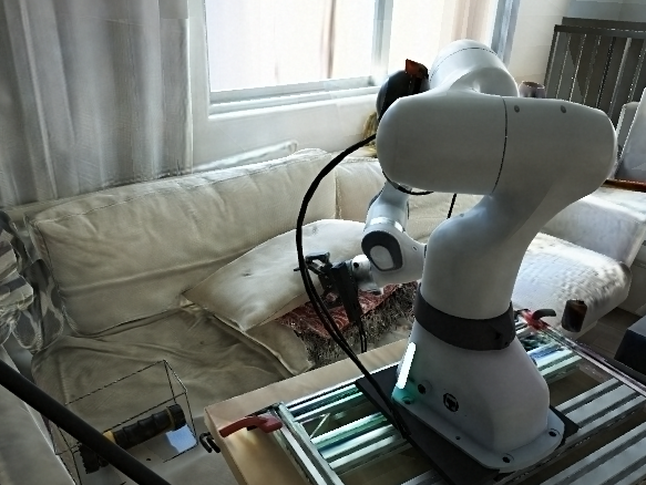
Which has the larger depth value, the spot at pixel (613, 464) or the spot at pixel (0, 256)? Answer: spot at pixel (0, 256)
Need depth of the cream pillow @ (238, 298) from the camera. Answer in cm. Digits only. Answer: 134
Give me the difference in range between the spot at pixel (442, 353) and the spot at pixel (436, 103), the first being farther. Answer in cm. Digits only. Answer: 9
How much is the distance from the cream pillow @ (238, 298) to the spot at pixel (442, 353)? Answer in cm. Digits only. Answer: 76
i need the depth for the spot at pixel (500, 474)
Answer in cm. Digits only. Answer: 62
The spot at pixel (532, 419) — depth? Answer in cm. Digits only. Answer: 64
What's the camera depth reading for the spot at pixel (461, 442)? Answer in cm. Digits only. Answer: 65
